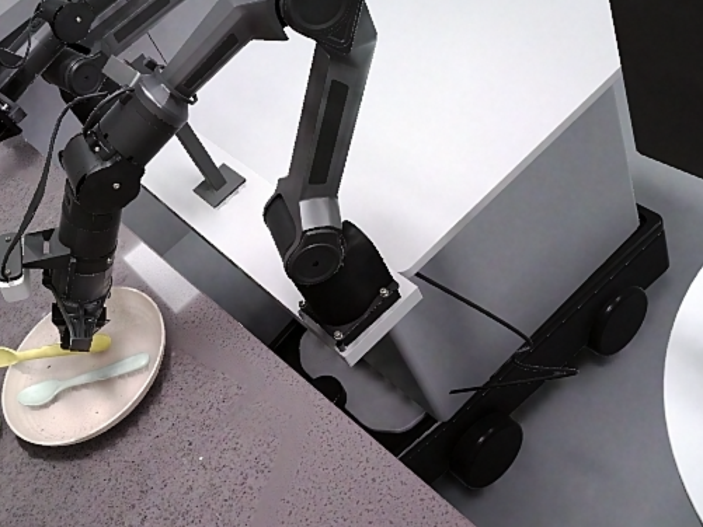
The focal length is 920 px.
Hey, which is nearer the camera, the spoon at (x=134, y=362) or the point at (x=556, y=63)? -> the spoon at (x=134, y=362)
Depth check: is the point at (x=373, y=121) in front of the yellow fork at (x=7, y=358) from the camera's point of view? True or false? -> false
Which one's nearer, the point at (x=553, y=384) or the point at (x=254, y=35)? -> the point at (x=254, y=35)
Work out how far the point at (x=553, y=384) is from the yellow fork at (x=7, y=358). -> 1.05 metres
